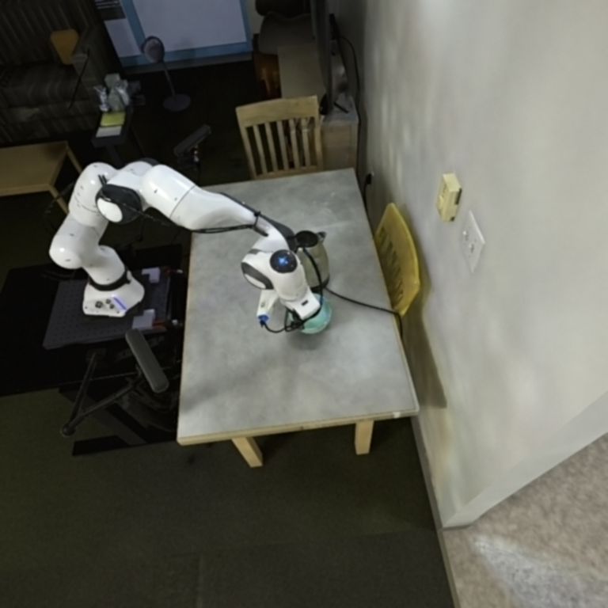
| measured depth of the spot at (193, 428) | 1.31 m |
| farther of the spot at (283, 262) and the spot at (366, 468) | the spot at (366, 468) |
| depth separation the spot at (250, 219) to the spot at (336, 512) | 0.69 m |
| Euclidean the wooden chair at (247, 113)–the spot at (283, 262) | 1.40 m |
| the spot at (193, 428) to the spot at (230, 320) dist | 0.41 m |
